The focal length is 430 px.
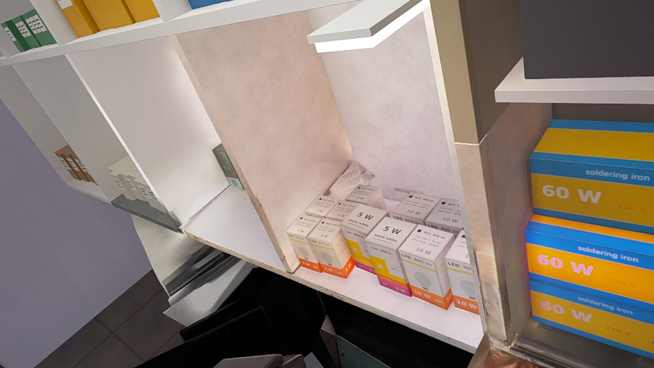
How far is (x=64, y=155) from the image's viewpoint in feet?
5.318

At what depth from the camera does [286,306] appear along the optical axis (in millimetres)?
1241

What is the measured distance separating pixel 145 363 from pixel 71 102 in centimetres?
83.9

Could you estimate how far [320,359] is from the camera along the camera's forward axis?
153.1 centimetres

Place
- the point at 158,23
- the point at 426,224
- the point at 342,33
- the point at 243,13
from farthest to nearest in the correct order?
the point at 426,224 > the point at 158,23 > the point at 243,13 > the point at 342,33

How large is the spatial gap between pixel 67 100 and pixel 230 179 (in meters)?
0.568

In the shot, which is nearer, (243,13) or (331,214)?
(243,13)

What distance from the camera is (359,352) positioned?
1267mm

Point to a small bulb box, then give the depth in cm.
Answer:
(306, 223), 80.1 cm

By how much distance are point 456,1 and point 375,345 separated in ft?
3.590

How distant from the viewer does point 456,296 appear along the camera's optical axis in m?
0.641

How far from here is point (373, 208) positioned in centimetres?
75.2

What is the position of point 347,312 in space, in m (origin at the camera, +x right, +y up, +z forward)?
(0.057, -0.367, 1.215)

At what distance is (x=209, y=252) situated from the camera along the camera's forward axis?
4.229 ft

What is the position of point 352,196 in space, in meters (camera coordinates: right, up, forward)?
(0.049, -0.024, 0.825)

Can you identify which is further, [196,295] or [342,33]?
[196,295]

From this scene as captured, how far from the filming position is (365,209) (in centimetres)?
75.6

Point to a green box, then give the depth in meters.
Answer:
(225, 167), 1.184 meters

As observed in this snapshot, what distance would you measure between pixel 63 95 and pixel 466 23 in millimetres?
1319
